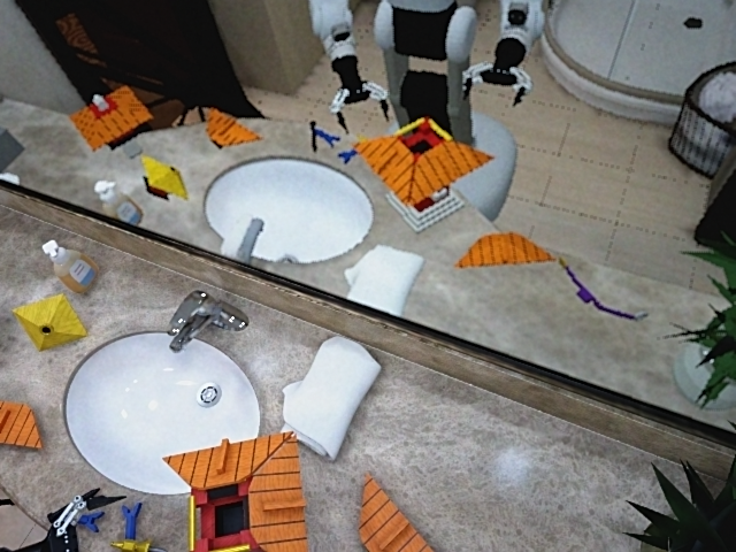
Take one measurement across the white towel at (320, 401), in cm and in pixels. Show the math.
Real span ≈ 22.2 cm
Endpoints: (300, 441), (351, 340)
Apparent span = √((351 − 300)² + (441 − 340)²) = 113 px
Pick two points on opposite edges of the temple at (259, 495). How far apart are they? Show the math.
Real span ≈ 17.2 cm
Endpoints: (188, 503), (302, 491)
Apparent span = √((302 − 188)² + (503 − 491)²) = 115 px
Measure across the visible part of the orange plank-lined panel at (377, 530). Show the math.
Real span ≈ 8.1 cm
Endpoints: (363, 543), (400, 512)
Apparent span = √((400 − 363)² + (543 − 512)²) = 48 px
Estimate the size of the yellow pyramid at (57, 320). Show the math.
Real span ≈ 11.7 cm
Endpoints: (25, 331), (76, 314)
Apparent span = √((76 − 25)² + (331 − 314)²) = 54 px
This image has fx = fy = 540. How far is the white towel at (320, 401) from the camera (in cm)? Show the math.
Depth = focal length × real span ÷ apparent span = 540 × 22.2 ÷ 113 = 106.1 cm
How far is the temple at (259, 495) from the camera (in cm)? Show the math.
Depth = focal length × real span ÷ apparent span = 540 × 17.2 ÷ 115 = 80.8 cm
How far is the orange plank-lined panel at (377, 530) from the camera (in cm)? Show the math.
Depth = focal length × real span ÷ apparent span = 540 × 8.1 ÷ 48 = 91.1 cm
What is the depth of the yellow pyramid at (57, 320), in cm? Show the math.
Depth = focal length × real span ÷ apparent span = 540 × 11.7 ÷ 54 = 117.0 cm
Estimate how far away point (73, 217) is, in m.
1.314
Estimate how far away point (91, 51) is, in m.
0.676
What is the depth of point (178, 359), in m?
1.340
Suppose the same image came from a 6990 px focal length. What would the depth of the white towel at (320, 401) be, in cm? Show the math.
Depth = focal length × real span ÷ apparent span = 6990 × 22.2 ÷ 113 = 1373.3 cm
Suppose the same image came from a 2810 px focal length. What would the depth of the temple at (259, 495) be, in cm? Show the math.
Depth = focal length × real span ÷ apparent span = 2810 × 17.2 ÷ 115 = 420.3 cm
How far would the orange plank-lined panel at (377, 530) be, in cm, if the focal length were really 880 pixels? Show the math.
Depth = focal length × real span ÷ apparent span = 880 × 8.1 ÷ 48 = 148.5 cm
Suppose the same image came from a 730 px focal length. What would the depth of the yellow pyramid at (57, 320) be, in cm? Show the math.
Depth = focal length × real span ÷ apparent span = 730 × 11.7 ÷ 54 = 158.2 cm
